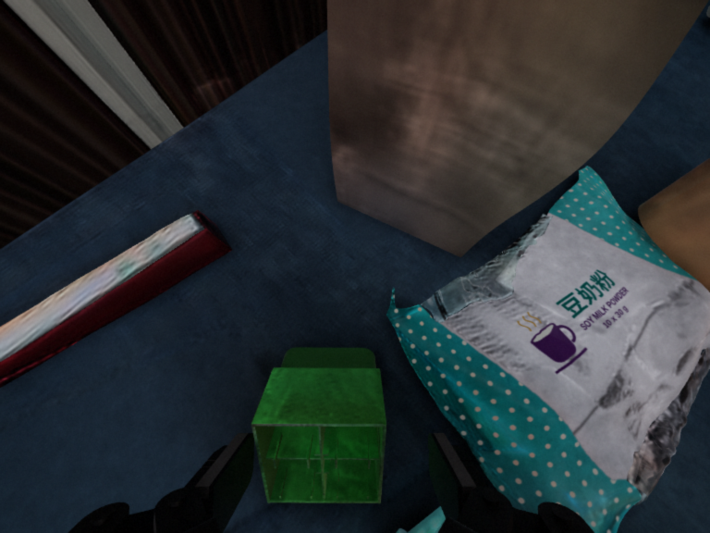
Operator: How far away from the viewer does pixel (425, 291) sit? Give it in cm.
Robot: 20.2 cm
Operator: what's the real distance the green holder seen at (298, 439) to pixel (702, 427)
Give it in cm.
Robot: 26.3 cm
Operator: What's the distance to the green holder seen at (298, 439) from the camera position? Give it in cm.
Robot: 14.6 cm
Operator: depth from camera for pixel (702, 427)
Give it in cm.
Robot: 17.4 cm
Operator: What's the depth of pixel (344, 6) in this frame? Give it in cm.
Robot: 9.5 cm
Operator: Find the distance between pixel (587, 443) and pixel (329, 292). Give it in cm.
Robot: 17.4 cm
